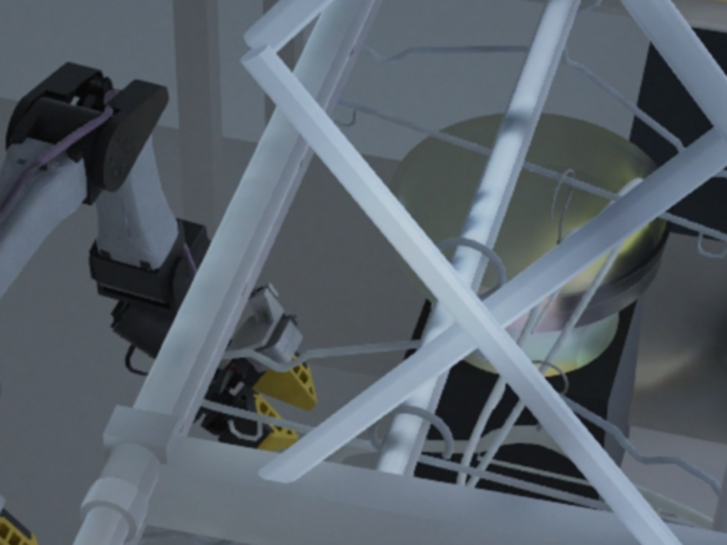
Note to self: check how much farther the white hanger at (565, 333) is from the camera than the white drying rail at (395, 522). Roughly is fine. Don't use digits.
Three feet.
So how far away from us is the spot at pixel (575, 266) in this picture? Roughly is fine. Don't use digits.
Four feet.
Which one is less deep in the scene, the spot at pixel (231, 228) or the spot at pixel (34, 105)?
The spot at pixel (231, 228).
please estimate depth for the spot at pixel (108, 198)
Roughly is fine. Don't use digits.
Eight feet.
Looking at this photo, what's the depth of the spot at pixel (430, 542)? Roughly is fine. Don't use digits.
Four feet.
